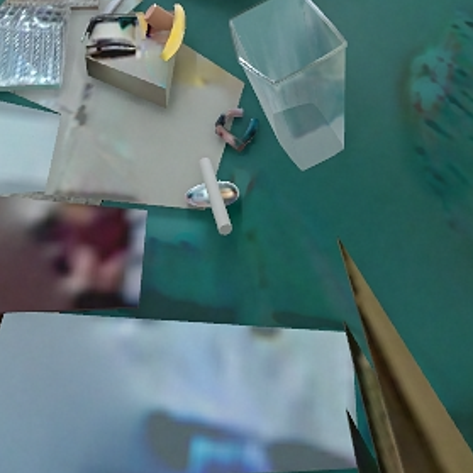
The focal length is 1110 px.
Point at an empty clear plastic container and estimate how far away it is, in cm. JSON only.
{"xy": [283, 60], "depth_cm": 207.6}
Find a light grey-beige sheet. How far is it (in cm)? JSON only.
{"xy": [111, 127], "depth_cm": 199.3}
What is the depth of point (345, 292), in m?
1.711
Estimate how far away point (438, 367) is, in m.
1.607
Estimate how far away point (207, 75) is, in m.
2.099
